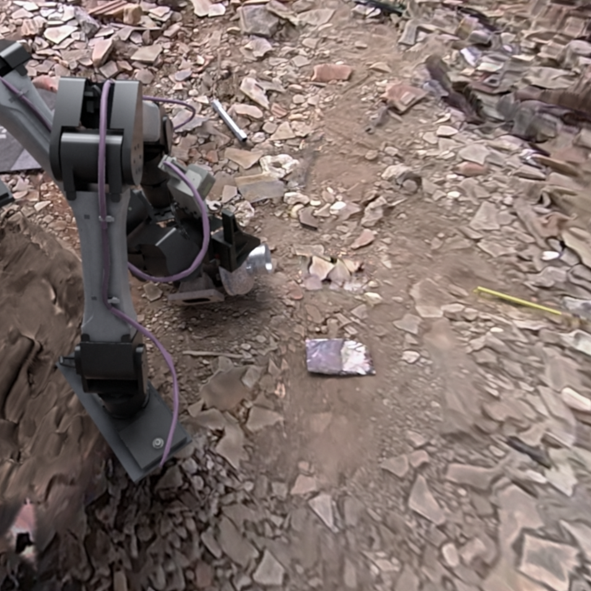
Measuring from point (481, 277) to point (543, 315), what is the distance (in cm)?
13.3

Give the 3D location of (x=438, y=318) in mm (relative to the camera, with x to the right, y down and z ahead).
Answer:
(267, 42, 1093)

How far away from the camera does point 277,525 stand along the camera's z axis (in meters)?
0.896

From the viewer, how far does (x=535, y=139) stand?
134.9cm

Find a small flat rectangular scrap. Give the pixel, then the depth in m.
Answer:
(326, 353), 1.035 m

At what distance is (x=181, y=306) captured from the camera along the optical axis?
42.38 inches

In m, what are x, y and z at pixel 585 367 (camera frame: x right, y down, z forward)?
(0.524, 0.129, 1.055)

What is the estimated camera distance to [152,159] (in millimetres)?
941

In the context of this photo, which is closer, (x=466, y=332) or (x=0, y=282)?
(x=0, y=282)

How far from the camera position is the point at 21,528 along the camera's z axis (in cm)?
85.4

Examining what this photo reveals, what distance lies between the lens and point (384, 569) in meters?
0.875

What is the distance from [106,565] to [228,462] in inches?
8.76

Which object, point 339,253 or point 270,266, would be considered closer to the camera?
point 270,266

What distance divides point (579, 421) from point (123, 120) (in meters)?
0.866

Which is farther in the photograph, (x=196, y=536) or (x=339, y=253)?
(x=339, y=253)

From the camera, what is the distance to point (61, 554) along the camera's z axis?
0.844 metres

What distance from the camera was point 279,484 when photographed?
0.924 m

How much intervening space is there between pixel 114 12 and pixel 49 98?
324 millimetres
